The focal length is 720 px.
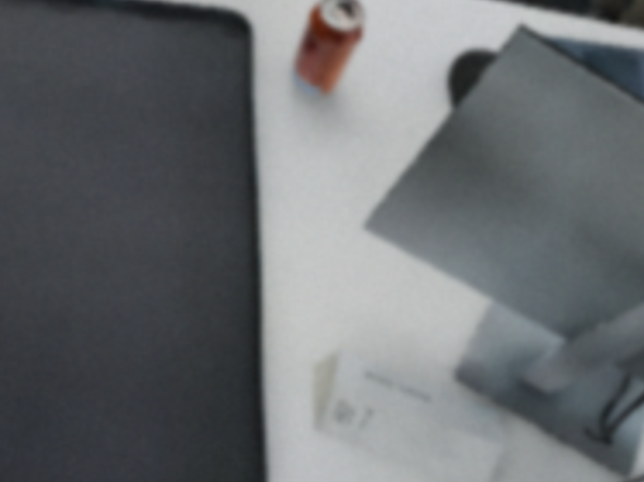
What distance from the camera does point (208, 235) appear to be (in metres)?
0.834

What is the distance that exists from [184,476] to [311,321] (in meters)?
0.225

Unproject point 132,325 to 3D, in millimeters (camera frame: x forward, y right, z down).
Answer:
(764, -200, 93)

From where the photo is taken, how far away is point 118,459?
70.1 cm

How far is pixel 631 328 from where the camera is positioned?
700mm

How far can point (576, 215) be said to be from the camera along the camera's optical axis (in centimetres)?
60.9

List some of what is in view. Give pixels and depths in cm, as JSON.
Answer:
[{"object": "long white block", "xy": [428, 428], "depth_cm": 78.2}, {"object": "red soda can", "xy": [322, 63], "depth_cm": 90.2}]

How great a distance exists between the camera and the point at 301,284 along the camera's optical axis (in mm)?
844

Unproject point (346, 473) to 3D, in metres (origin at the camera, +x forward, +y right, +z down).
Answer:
(0.761, 0.026, 0.255)

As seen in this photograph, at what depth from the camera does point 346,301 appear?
2.792 ft

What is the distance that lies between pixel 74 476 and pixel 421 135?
0.605 metres

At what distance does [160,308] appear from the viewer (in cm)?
78.1

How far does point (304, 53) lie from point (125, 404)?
46.5 centimetres

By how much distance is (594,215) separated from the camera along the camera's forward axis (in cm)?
60.0
